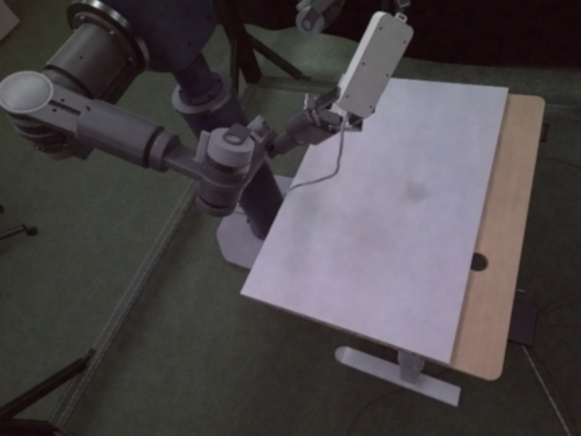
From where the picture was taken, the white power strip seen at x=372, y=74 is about 0.66 m away.
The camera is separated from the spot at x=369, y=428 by 1.31 m.
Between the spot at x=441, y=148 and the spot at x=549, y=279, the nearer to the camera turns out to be the spot at x=441, y=148.
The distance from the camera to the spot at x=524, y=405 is 1.24 m.
